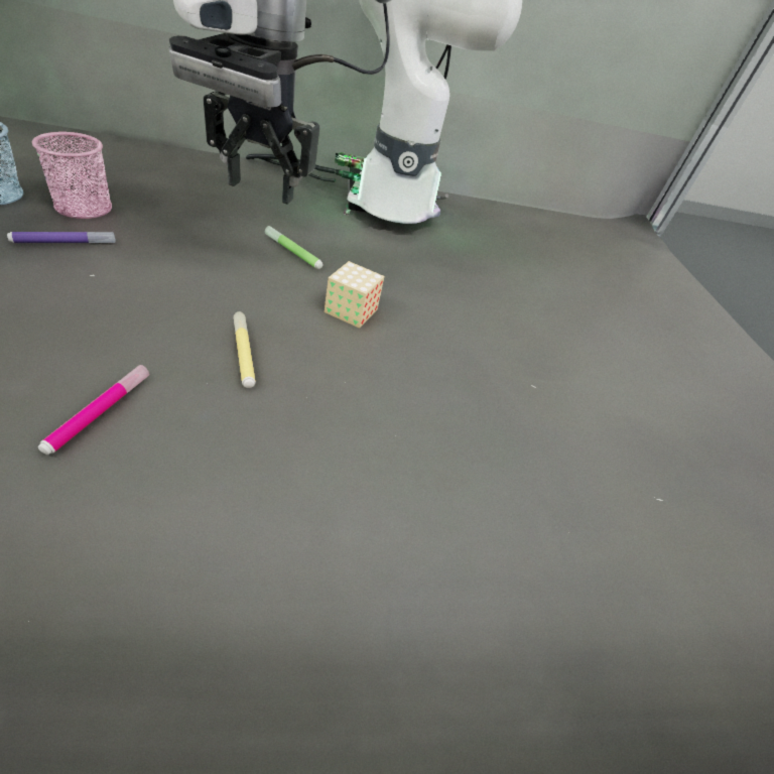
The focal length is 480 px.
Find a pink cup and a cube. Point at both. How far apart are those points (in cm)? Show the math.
Pink cup: at (86, 206), depth ≈ 78.4 cm
Cube: at (346, 301), depth ≈ 67.7 cm
Offset in the image plane ≈ 46.8 cm
Depth offset = 78.4 - 67.7 = 10.7 cm
Straight-line distance = √(offset in the image plane² + depth offset²) = √(46.8² + 10.7²) = 48.0 cm
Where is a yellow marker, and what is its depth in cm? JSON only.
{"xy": [243, 337], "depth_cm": 61.0}
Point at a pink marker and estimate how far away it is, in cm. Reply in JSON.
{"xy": [61, 434], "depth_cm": 46.2}
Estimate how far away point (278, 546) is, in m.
0.437
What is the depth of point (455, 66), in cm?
98.0
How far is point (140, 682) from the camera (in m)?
0.345
